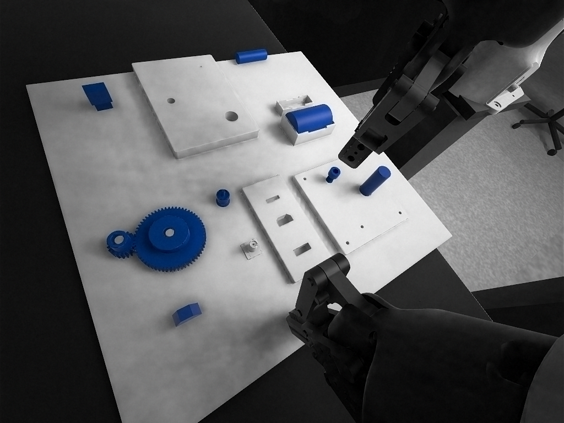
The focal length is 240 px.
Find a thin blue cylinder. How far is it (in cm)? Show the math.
Location: (243, 58)
Edges: (235, 58), (267, 53)
Span in the image = √((267 - 235)² + (58 - 53)²) = 32 px
Physical span ≈ 5.1 cm
Distance = focal length · physical span / span in the image = 240 · 5.1 / 32 = 38.2 cm
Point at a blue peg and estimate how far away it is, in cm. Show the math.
Location: (381, 175)
Edges: (361, 194), (387, 168)
Span in the image = √((387 - 361)² + (194 - 168)²) = 37 px
Physical span ≈ 4.4 cm
Distance = focal length · physical span / span in the image = 240 · 4.4 / 37 = 28.5 cm
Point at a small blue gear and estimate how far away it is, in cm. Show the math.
Location: (123, 250)
Edges: (121, 230), (121, 257)
Span in the image = 257 - 230 = 27 px
Physical span ≈ 2.4 cm
Distance = focal length · physical span / span in the image = 240 · 2.4 / 27 = 21.3 cm
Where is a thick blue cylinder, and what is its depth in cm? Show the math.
Location: (321, 115)
Edges: (307, 108), (312, 131)
Span in the image = √((312 - 307)² + (131 - 108)²) = 24 px
Physical span ≈ 3.0 cm
Distance = focal length · physical span / span in the image = 240 · 3.0 / 24 = 30.0 cm
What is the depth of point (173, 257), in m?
0.22
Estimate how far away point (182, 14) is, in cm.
40.7
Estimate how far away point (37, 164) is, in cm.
24.3
